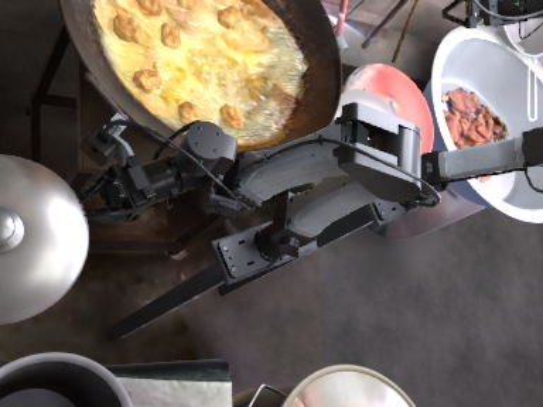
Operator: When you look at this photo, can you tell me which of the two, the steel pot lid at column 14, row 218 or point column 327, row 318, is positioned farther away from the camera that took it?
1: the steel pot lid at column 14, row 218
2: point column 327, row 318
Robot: 2
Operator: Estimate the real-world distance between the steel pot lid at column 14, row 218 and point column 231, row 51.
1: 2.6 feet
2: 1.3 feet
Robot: 1
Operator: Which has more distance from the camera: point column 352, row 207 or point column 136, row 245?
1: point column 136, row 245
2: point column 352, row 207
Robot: 1
